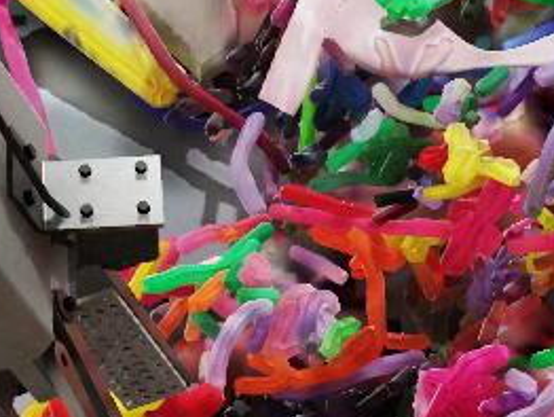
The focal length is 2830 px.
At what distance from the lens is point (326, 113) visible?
3.735 feet

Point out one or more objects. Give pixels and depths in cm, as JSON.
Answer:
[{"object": "pink ribbon", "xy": [373, 49], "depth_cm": 112.3}]

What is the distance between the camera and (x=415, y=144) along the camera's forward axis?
112.0 cm

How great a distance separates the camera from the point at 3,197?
0.783m

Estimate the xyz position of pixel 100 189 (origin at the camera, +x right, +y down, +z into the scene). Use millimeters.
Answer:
(-50, -5, 804)

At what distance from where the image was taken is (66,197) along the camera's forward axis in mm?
802

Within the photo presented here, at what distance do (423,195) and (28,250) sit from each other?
0.326 m

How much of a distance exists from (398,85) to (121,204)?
0.389 meters

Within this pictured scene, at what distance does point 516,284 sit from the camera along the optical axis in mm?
1094

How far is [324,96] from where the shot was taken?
3.749 feet

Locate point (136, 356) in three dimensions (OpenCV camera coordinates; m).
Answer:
(-0.045, 0.047, 0.897)

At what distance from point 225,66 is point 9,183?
42.0 centimetres

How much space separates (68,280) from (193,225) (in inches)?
12.66

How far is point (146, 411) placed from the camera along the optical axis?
3.444ft

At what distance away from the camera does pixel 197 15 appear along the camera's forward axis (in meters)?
1.198
